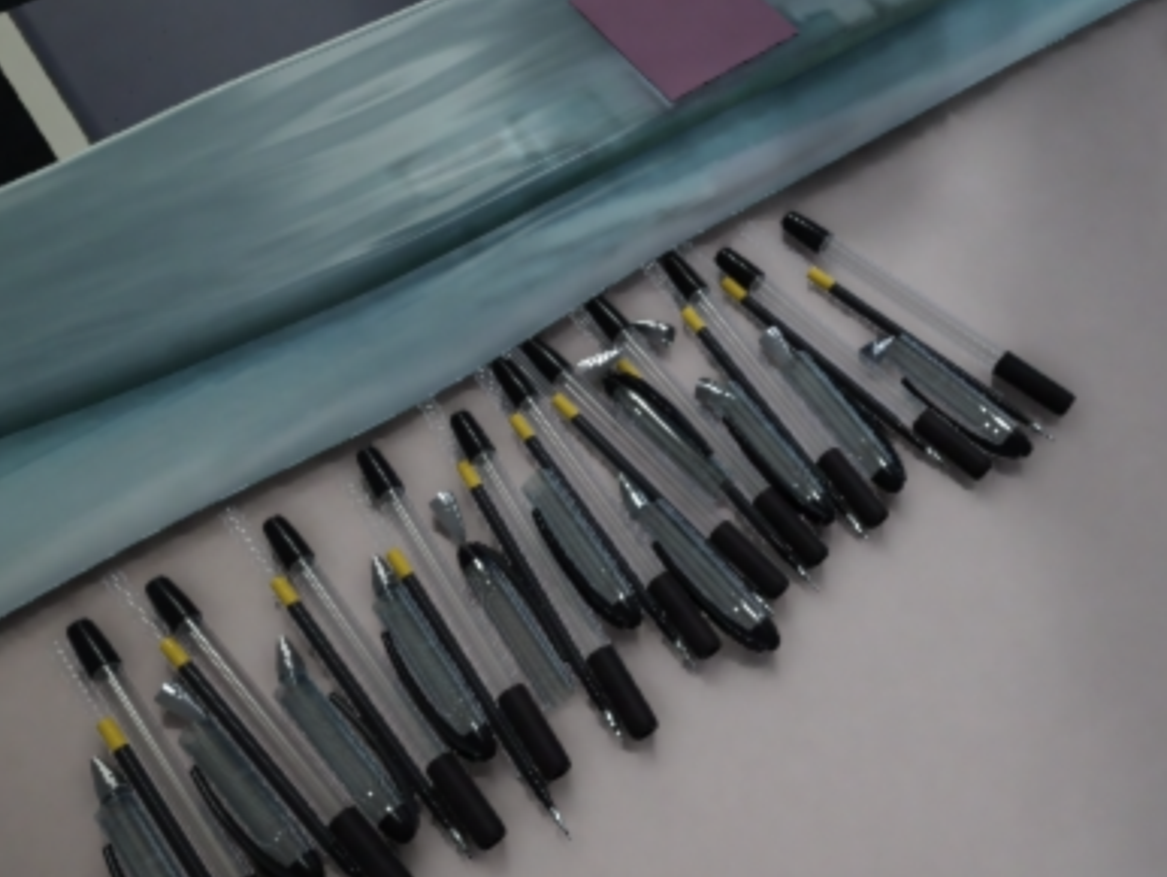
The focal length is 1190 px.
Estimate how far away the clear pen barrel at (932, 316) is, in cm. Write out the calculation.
True size ≈ 12.5 cm
Endpoints: (783, 216), (1069, 408)
Apparent size = √((1069 − 783)² + (408 − 216)²) = 344 px
Depth = focal length × true size ÷ apparent size = 1190 × 12.5 ÷ 344 = 43.2 cm
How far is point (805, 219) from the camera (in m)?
0.441
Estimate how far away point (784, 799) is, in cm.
34.5
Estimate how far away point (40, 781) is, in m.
0.339
